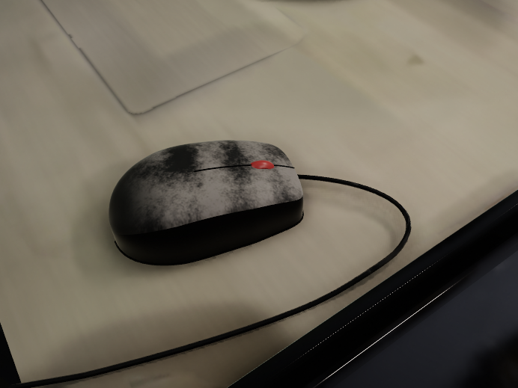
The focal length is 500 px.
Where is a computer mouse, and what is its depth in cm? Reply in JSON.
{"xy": [156, 221], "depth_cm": 24.7}
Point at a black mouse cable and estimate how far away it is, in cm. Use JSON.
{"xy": [59, 380], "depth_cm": 22.5}
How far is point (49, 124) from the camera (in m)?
0.339
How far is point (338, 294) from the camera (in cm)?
25.3
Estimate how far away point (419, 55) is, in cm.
37.4
